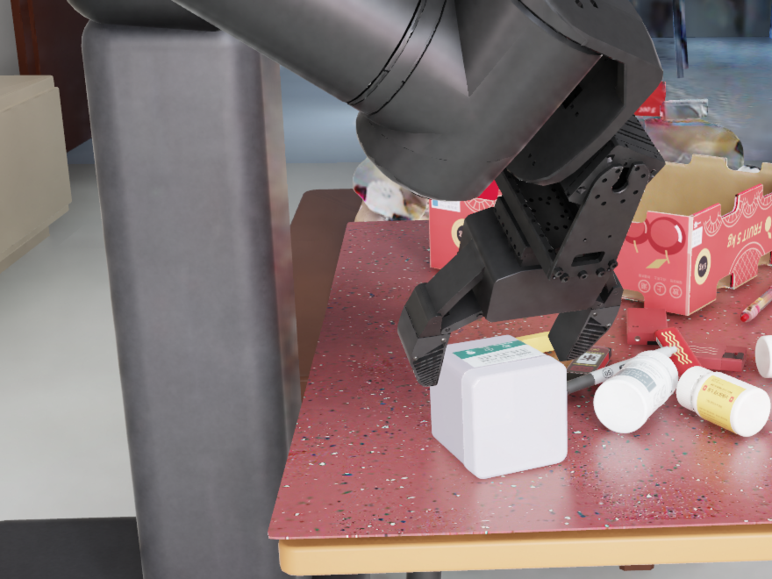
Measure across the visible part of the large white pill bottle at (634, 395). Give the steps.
Physical span: about 3.9 cm
Edge pixels: (613, 375), (652, 413)
Apparent span = sqrt((652 - 613)^2 + (413 - 375)^2) = 54 px
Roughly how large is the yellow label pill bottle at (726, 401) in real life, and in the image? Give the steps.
Physical span: about 5.7 cm
Edge pixels: (694, 386), (767, 420)
Apparent span = sqrt((767 - 694)^2 + (420 - 386)^2) = 81 px
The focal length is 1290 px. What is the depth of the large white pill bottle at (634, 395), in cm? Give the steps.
Depth = focal length * physical span / apparent span = 1290 * 3.9 / 54 = 93.2 cm
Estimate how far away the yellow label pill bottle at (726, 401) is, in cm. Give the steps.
Depth = focal length * physical span / apparent span = 1290 * 5.7 / 81 = 90.8 cm
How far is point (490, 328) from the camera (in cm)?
114.9
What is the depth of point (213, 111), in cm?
101.7
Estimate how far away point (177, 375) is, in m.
1.092
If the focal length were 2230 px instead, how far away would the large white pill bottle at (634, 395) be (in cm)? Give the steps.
Depth = focal length * physical span / apparent span = 2230 * 3.9 / 54 = 161.1 cm
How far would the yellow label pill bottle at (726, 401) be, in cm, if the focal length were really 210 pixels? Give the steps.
Depth = focal length * physical span / apparent span = 210 * 5.7 / 81 = 14.8 cm
